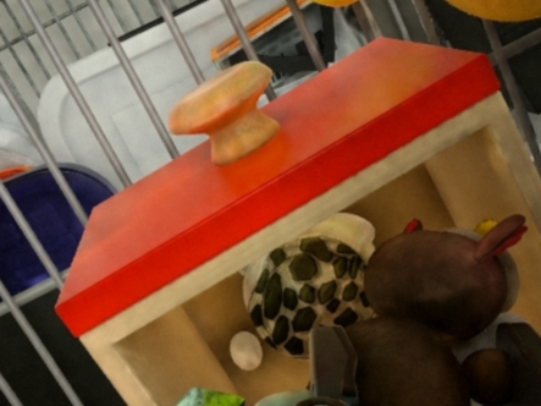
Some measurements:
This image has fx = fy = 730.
Q1. What is the distance between the surface at <200, 157> and the surface at <185, 365>, measured point to point? Answer in cm.
A1. I'd say 6.5 centimetres.

Q2. Tell me the distance from the viewpoint to the surface at <496, 377>. Answer in cm.
A2. Approximately 15.2 centimetres.

Q3. Range to the surface at <379, 144>? Answer in cm.
A3. The camera is 16.8 centimetres from the surface at <379, 144>.

Q4. how far apart the surface at <379, 144> and the surface at <233, 197>
Answer in cm.
A4. Just about 3.6 centimetres.

Q5. camera to the surface at <185, 365> distance pls
Answer in cm.
A5. 22.5 centimetres, roughly.

Q6. Is the surface at <417, 188> further back in the scene than the surface at <424, 278>? (yes/no)
A6. Yes.

